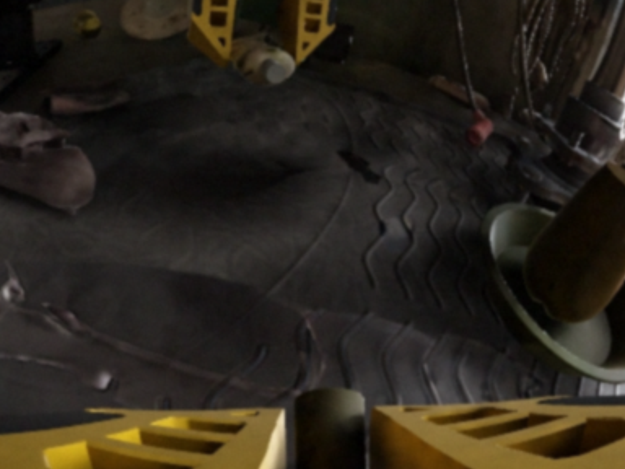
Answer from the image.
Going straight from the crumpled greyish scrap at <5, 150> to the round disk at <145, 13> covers 0.389 m.
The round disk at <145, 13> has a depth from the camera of 0.429 m.
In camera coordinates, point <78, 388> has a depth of 0.102 m.
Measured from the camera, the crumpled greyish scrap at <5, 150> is 0.161 m away.
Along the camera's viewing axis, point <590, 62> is 0.362 m out.
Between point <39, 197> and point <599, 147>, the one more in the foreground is point <39, 197>.
